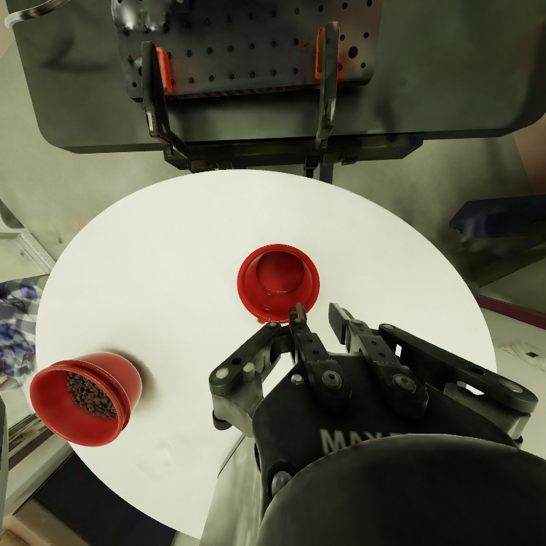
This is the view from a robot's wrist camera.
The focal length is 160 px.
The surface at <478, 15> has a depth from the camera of 19.0 cm.
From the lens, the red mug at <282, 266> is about 25.3 cm away.
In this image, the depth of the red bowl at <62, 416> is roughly 29.2 cm.
